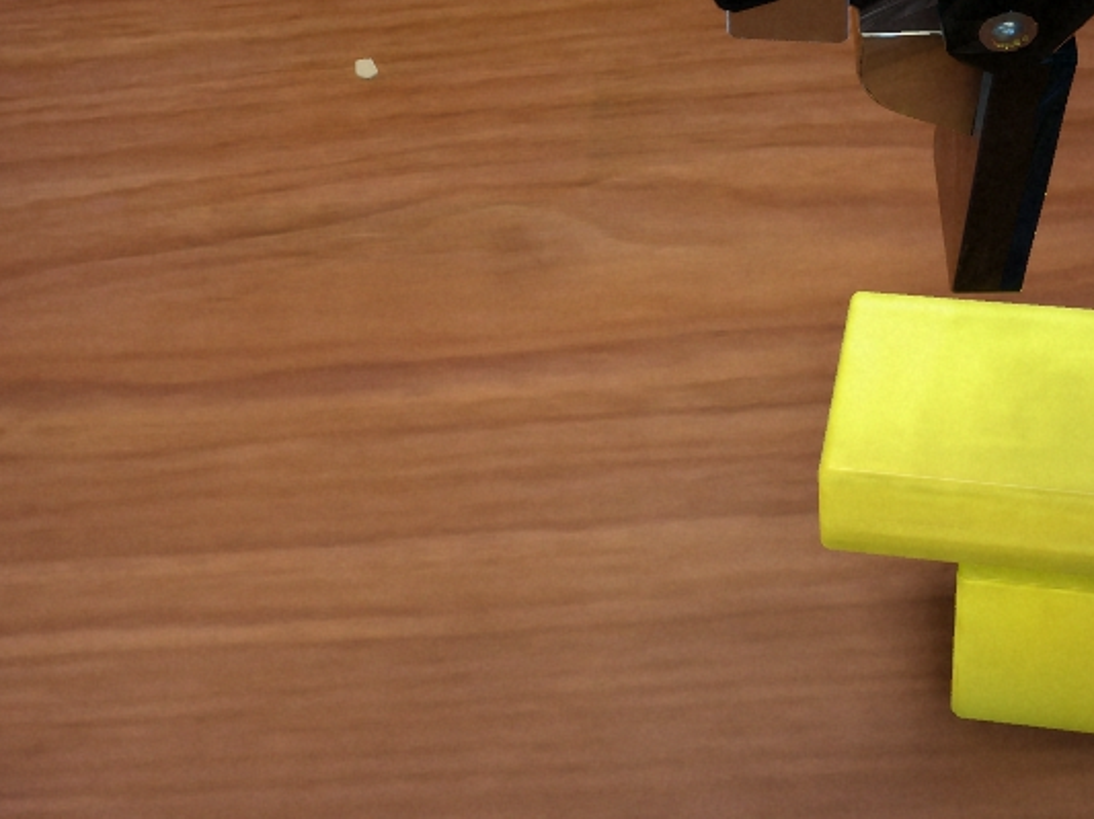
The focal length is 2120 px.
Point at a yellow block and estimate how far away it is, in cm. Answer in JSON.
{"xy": [1068, 464], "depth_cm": 23.3}
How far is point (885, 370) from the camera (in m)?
0.245
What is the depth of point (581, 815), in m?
0.264
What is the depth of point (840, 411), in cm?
24.2
